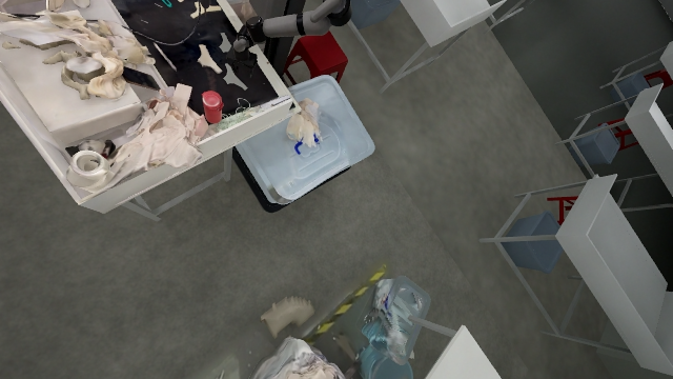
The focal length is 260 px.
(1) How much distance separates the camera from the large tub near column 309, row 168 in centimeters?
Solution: approx. 139 cm
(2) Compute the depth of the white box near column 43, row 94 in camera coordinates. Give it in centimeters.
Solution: approx. 84 cm
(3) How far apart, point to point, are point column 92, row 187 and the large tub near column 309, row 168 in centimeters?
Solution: approx. 85 cm
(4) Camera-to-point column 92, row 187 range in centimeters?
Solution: approx. 82 cm
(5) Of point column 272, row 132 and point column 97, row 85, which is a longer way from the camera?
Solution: point column 272, row 132
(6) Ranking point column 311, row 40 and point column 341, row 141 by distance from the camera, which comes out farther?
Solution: point column 311, row 40
